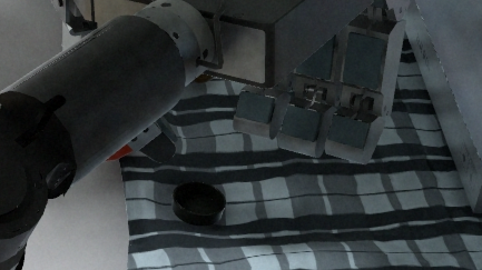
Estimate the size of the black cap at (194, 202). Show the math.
Physical span ≈ 3.4 cm
Opposite edges: (172, 200), (224, 207)
Apparent span = sqrt((224 - 172)^2 + (207 - 200)^2) = 52 px
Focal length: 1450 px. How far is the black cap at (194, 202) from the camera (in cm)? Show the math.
Distance = focal length * physical span / apparent span = 1450 * 3.4 / 52 = 94.8 cm
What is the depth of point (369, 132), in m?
0.834
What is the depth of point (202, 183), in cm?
89.9
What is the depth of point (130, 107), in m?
0.627
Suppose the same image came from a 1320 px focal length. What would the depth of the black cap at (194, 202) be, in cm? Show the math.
Distance = focal length * physical span / apparent span = 1320 * 3.4 / 52 = 86.3 cm
